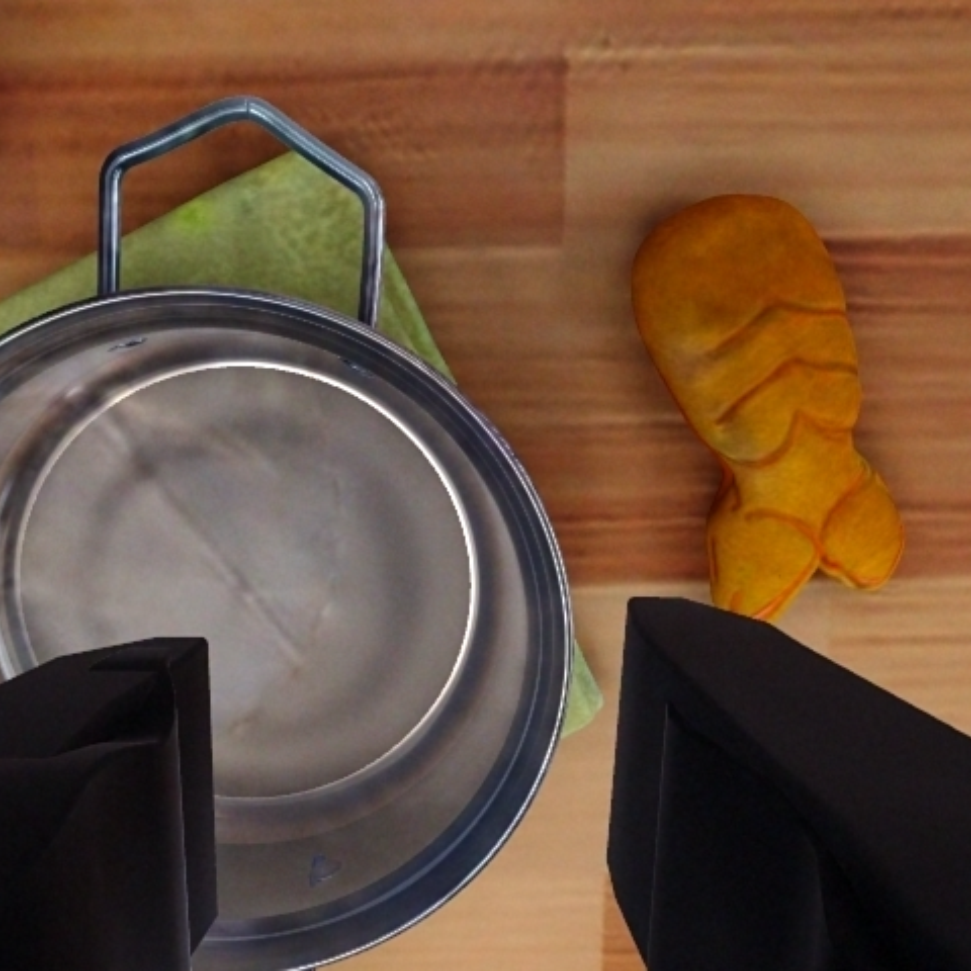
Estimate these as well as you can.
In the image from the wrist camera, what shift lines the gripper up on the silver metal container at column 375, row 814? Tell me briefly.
0.5 cm left and 4.5 cm down, then it's aligned.

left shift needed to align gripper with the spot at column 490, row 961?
No

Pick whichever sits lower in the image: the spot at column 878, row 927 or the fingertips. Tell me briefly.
The spot at column 878, row 927 is lower in the image.

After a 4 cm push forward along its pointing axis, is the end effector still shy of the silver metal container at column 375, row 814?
Yes

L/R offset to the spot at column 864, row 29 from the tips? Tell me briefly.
It comes to 7.5 cm right.

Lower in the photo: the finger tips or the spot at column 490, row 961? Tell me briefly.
In the photo, the spot at column 490, row 961 appears lower than the finger tips.

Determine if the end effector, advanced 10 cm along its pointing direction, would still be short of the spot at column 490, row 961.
No

